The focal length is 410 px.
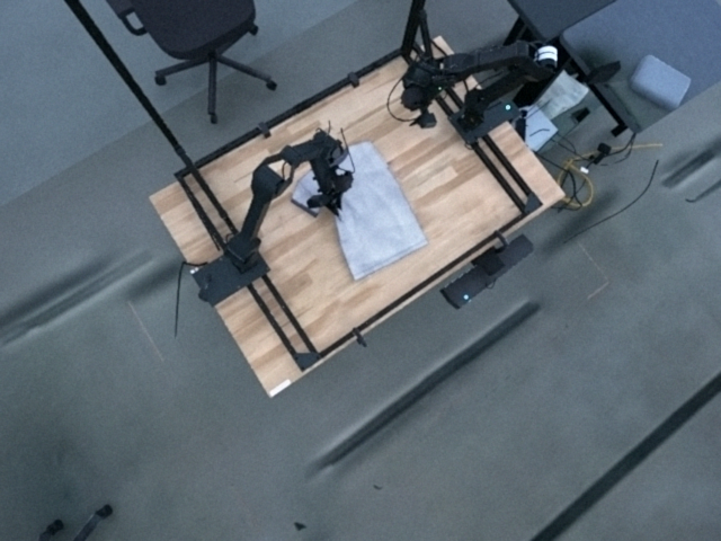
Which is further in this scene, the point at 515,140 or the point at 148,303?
the point at 148,303

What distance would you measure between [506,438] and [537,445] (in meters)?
0.160

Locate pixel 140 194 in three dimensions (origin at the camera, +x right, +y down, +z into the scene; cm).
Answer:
(-112.9, -39.0, 212.5)

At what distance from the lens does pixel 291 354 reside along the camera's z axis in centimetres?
128.1

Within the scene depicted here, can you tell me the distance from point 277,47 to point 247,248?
1686mm

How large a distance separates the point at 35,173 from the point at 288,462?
192.2cm

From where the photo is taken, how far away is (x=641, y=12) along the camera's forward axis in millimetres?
1697

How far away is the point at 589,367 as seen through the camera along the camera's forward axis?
2.125m

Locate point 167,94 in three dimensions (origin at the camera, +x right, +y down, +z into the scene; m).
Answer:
(-1.047, -0.956, 2.247)

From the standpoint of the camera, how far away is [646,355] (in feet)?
7.092

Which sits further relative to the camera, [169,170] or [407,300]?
[169,170]

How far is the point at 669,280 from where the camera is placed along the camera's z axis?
2257 millimetres

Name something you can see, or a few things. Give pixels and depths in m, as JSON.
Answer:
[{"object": "chair", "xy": [87, 532], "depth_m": 1.709}]

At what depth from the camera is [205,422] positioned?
193.3 centimetres

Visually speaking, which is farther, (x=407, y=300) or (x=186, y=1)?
(x=186, y=1)

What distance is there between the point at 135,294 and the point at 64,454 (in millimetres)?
763

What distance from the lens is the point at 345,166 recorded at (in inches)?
56.47

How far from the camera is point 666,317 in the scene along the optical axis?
2213 millimetres
